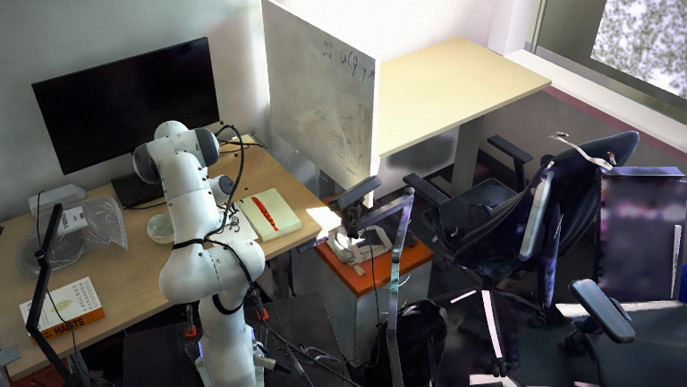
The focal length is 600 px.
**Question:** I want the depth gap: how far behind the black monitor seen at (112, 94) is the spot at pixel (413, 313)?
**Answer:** 0.35 metres

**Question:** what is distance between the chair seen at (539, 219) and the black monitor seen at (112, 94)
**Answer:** 1.58 metres

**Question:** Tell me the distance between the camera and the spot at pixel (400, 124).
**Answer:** 2.58 metres

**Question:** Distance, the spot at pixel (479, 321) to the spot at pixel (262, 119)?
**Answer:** 1.43 metres

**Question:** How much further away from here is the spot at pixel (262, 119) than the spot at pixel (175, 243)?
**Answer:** 1.37 metres

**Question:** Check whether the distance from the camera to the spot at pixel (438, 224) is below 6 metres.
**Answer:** yep

